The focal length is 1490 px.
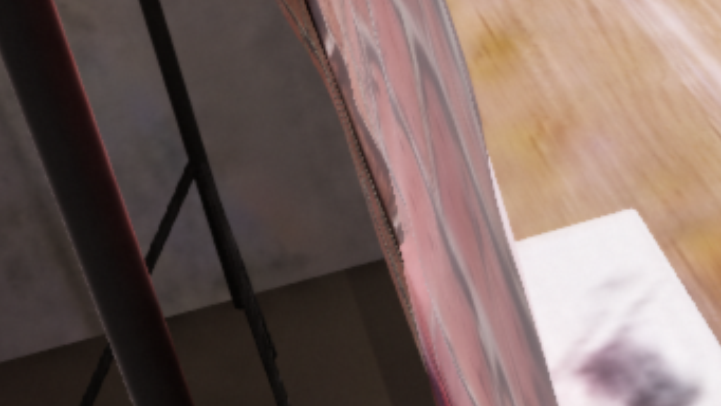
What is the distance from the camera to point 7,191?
6.727ft

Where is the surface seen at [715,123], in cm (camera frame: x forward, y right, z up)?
(74.5, 17.9, 4.0)

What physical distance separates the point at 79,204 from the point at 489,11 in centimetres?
39.6

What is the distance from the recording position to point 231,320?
216.0 centimetres

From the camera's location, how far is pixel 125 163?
2061 millimetres

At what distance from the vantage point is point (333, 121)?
6.838ft

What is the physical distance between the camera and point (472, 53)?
33.62 inches

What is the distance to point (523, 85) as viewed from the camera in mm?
813

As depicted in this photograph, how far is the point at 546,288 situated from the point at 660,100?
22.3 centimetres

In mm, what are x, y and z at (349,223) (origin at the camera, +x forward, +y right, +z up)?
(2171, -15, -29)

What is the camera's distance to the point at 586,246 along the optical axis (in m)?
0.603

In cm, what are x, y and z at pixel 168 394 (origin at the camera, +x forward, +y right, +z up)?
(61.4, -7.9, -7.8)

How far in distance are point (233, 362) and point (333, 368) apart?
5.86 inches

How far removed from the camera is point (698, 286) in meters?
0.641

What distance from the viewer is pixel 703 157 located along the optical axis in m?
0.722

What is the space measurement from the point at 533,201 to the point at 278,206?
143.1cm
